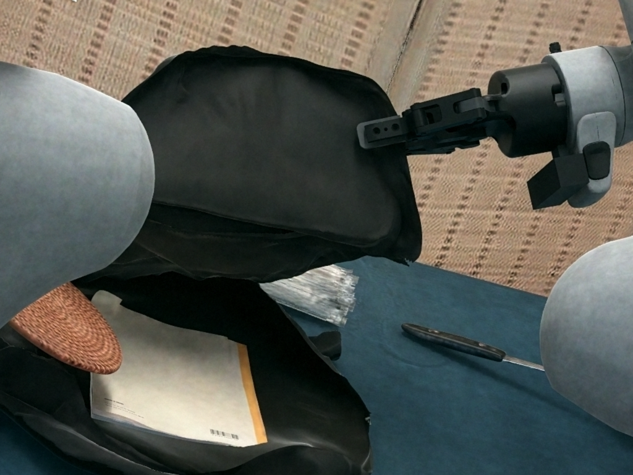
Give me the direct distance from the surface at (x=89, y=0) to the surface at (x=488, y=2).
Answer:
Close to 1.4 ft.
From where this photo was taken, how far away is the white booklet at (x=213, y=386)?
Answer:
Roughly 5.6 ft.
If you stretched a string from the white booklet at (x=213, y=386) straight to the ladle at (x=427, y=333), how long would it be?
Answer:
Close to 1.1 ft.
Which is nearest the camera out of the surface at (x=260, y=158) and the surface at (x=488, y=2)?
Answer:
The surface at (x=260, y=158) is nearer the lens.
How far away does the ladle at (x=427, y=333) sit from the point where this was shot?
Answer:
It's roughly 6.5 ft from the lens.
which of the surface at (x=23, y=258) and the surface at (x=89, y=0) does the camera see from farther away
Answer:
The more distant is the surface at (x=89, y=0).
